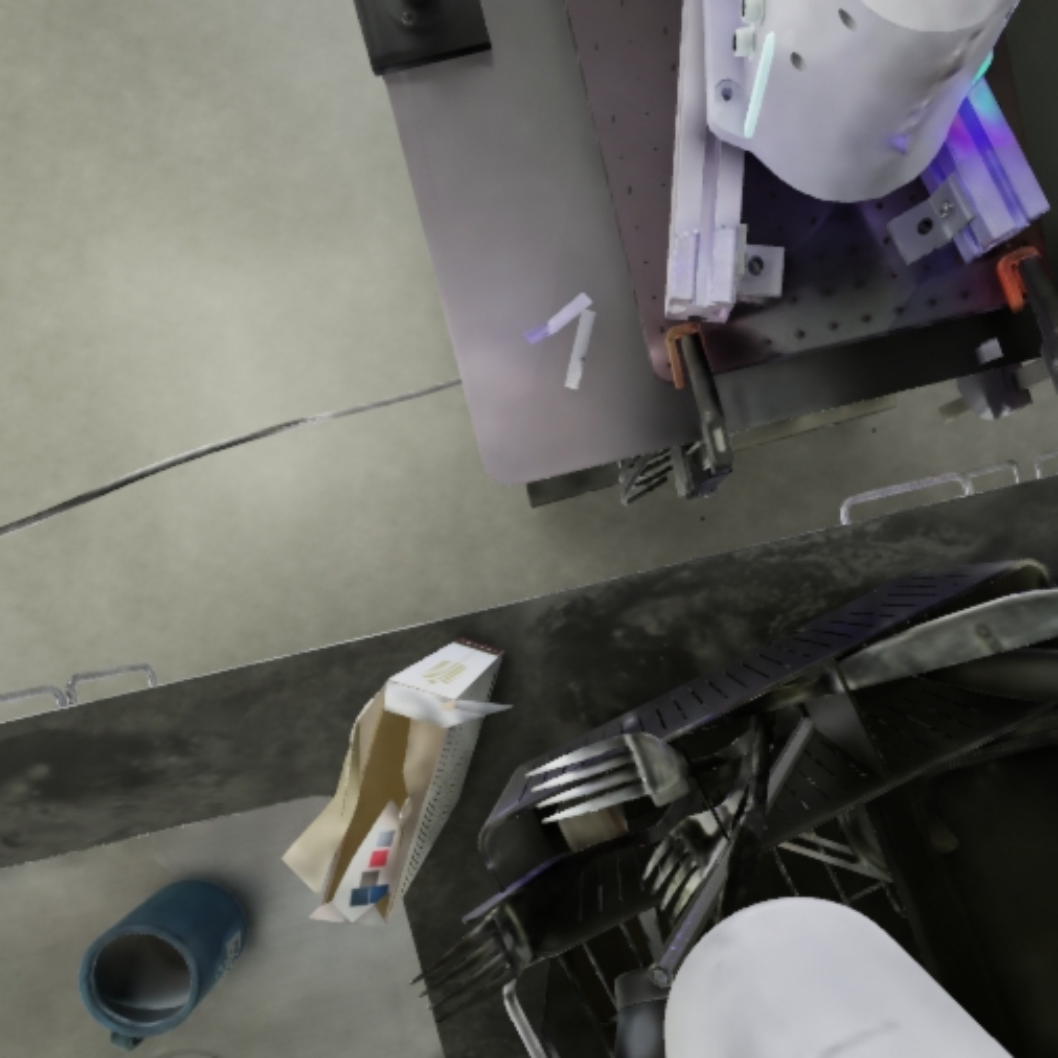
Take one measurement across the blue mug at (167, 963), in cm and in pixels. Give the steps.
Physical size ≈ 8.1 cm
Edges: (128, 913), (198, 1003)
Size in the image = sqrt((198 - 128)^2 + (1003 - 913)^2) = 114 px
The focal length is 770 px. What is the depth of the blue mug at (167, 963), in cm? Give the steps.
Depth = focal length * physical size / size in the image = 770 * 8.1 / 114 = 54.7 cm
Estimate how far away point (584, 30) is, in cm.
54.6
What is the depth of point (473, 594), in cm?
132.5
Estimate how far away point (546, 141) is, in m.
0.564
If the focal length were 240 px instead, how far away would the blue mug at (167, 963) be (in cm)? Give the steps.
Depth = focal length * physical size / size in the image = 240 * 8.1 / 114 = 17.1 cm
